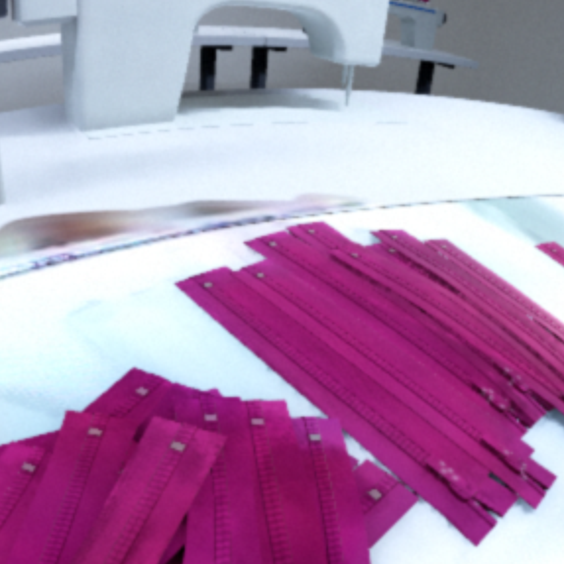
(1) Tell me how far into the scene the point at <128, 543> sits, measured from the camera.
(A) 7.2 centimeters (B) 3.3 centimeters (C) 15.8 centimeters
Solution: C
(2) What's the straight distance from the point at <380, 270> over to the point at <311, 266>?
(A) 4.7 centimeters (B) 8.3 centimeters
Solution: A
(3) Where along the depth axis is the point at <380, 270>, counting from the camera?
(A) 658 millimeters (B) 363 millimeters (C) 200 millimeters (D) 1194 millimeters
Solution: B
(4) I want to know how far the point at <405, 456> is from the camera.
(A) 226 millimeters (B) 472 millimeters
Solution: A
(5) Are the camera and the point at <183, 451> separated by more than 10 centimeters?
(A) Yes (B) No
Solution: A
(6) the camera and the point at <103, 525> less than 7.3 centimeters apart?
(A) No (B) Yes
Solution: A
